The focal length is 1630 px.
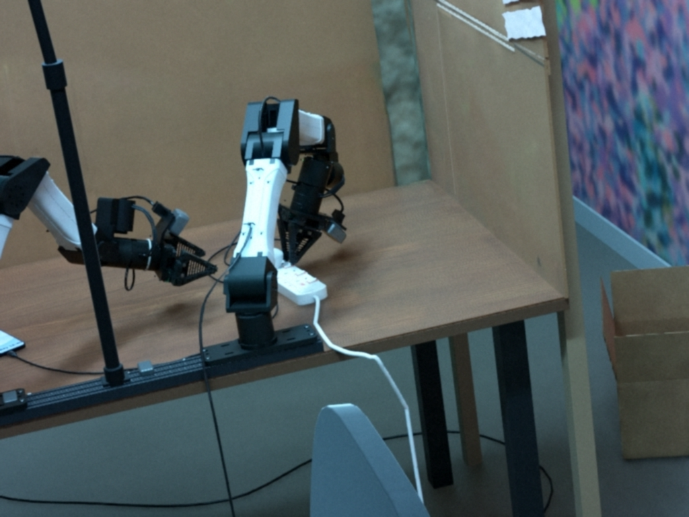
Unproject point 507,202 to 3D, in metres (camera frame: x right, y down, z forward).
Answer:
(0.312, -0.106, 3.123)

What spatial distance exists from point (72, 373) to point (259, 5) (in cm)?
97.3

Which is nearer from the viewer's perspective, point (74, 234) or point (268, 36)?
point (74, 234)

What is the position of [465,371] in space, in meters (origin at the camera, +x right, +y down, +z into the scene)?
(0.286, 0.267, 3.846)

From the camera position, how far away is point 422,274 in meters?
3.11

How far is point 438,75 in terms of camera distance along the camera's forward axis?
340.8cm

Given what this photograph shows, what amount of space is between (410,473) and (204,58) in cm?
115.2

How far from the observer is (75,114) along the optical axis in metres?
3.42

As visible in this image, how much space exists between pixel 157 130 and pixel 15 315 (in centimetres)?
53.2

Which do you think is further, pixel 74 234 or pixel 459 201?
pixel 459 201

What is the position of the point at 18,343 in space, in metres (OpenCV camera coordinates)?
(-0.605, 0.158, 3.032)

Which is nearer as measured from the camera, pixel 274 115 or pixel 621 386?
pixel 274 115

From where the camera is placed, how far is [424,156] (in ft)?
11.91

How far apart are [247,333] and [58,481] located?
1.53 meters

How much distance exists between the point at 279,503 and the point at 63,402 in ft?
4.07

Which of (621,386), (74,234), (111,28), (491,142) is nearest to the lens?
(74,234)

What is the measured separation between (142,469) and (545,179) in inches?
66.13

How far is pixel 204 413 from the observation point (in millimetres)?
4410

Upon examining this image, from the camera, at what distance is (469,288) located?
301.3 cm

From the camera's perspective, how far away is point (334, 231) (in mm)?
3173

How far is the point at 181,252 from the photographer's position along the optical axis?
2.99 m

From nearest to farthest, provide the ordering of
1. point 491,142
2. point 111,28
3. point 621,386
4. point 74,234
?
1. point 74,234
2. point 491,142
3. point 111,28
4. point 621,386

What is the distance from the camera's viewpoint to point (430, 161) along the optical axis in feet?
11.86
